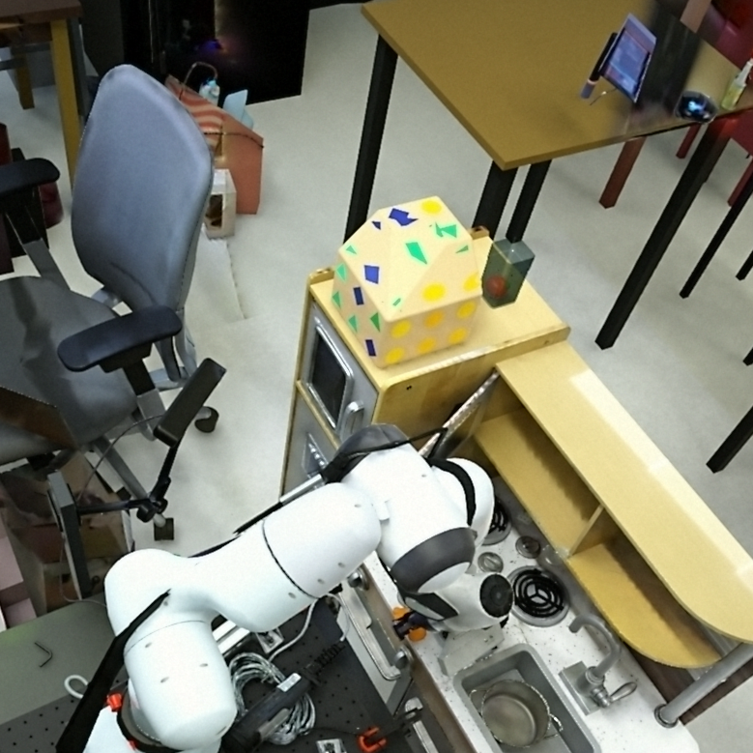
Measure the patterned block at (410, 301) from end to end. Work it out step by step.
True size ≈ 24.5 cm
Opposite edges: (382, 208), (427, 353)
Apparent size = √((427 − 382)² + (353 − 208)²) = 152 px
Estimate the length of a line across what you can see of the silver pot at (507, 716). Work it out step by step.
True size ≈ 13.5 cm
Opposite edges: (496, 681), (535, 744)
Apparent size = √((535 − 496)² + (744 − 681)²) = 74 px
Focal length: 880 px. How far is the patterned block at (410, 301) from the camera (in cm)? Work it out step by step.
Distance = focal length × true size / apparent size = 880 × 24.5 / 152 = 141.8 cm
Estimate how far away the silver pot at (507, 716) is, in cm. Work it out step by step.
Distance = focal length × true size / apparent size = 880 × 13.5 / 74 = 160.5 cm
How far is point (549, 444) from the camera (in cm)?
166.9
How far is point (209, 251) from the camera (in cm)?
306.2
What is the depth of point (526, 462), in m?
1.639
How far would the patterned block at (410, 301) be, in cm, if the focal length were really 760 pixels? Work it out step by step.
Distance = focal length × true size / apparent size = 760 × 24.5 / 152 = 122.5 cm
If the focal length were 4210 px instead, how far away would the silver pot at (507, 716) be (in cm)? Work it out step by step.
Distance = focal length × true size / apparent size = 4210 × 13.5 / 74 = 768.0 cm
